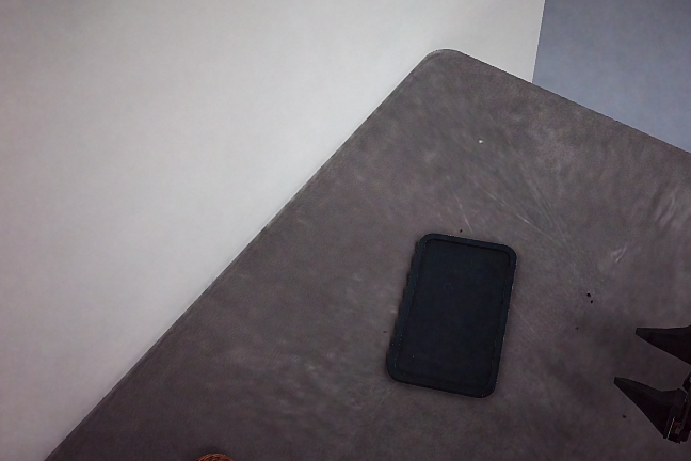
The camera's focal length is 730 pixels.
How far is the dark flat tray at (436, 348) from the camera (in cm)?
114.0
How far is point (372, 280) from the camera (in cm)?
119.2
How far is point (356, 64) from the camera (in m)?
1.278
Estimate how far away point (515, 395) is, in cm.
107.5
